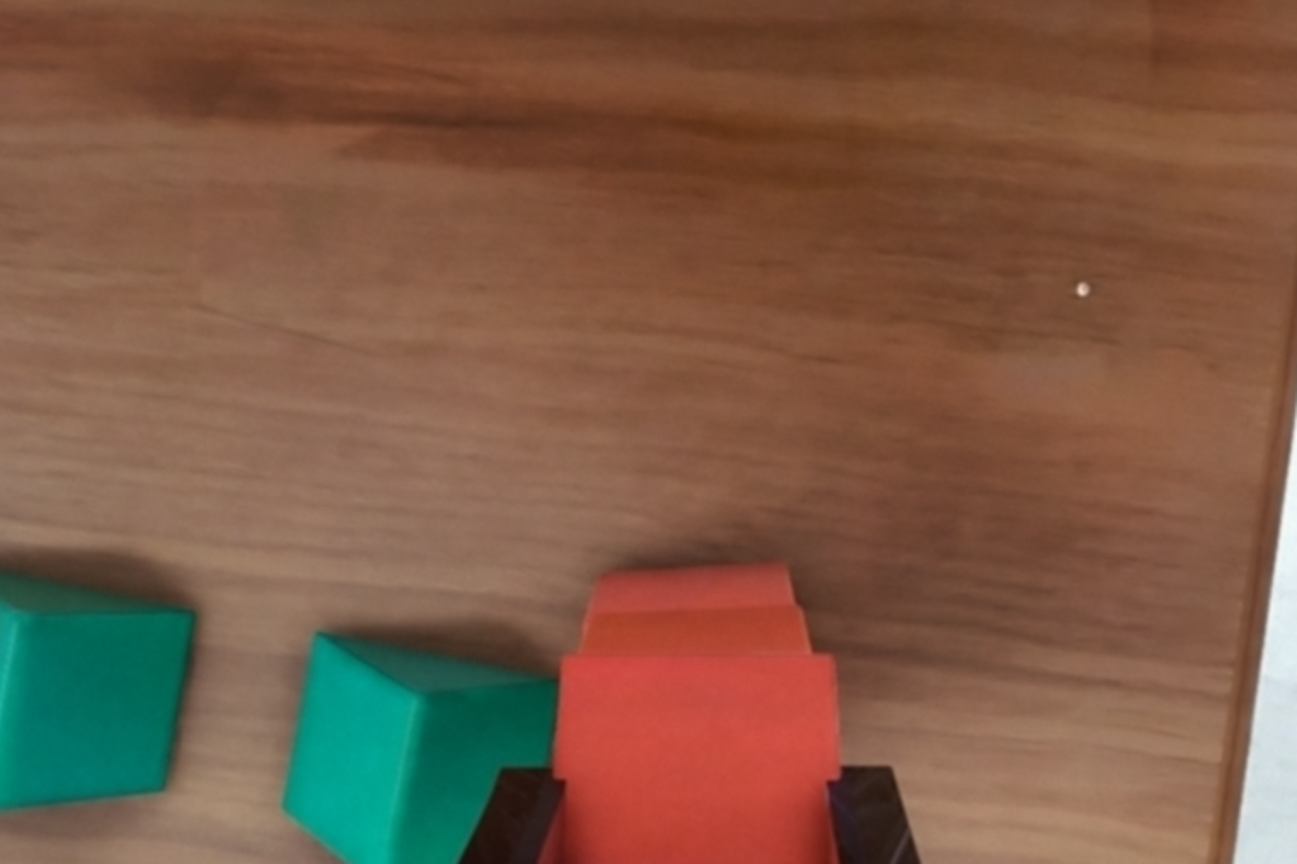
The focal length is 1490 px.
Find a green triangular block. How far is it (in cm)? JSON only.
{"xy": [70, 670], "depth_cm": 21.7}
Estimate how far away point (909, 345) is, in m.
0.228
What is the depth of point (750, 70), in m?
0.225
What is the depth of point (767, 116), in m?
0.225
